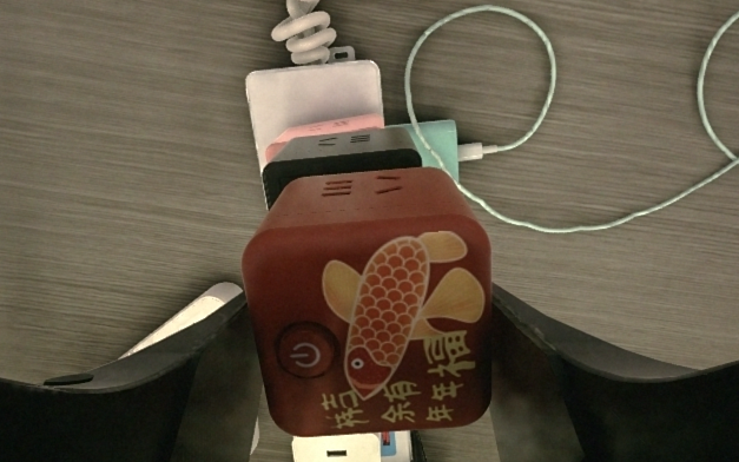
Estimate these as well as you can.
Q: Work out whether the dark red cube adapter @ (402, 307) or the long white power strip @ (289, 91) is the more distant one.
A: The long white power strip
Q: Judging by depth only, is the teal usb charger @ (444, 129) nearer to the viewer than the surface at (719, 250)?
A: Yes
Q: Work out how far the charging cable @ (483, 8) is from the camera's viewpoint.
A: Approximately 293 mm
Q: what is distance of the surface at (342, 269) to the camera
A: Approximately 107 mm
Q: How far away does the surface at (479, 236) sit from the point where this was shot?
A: Approximately 106 mm
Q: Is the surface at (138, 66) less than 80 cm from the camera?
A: Yes
